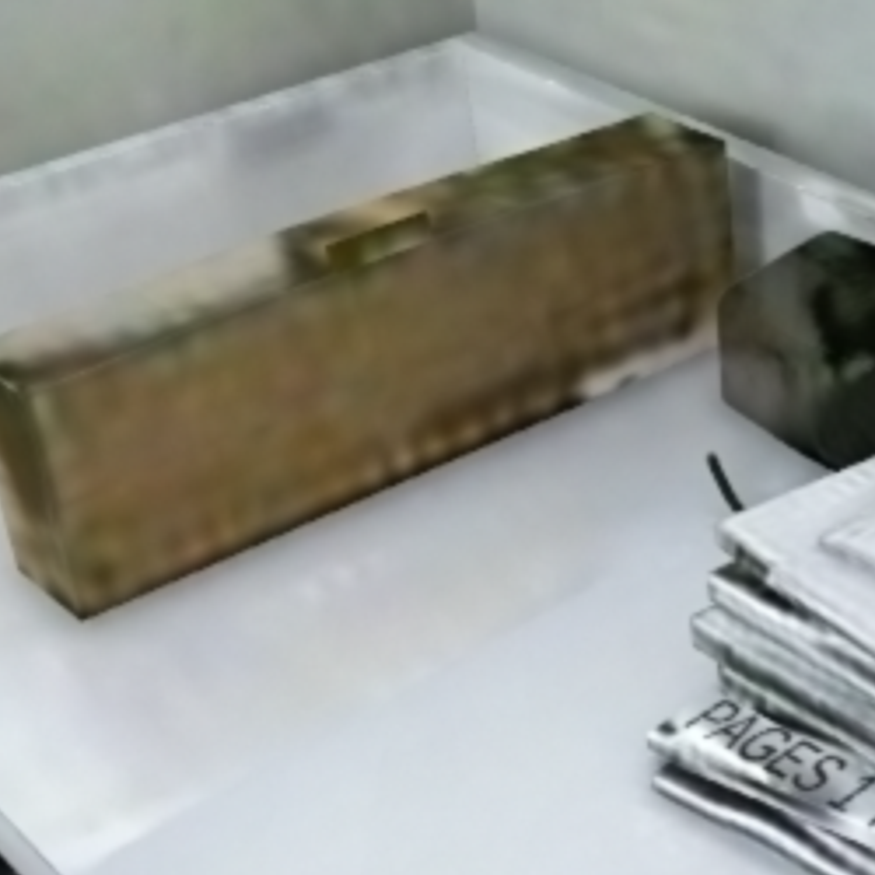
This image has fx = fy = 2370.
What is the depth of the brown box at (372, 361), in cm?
131.4
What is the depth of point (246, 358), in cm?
125.4
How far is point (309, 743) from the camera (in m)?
1.152
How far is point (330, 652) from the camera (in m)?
1.217
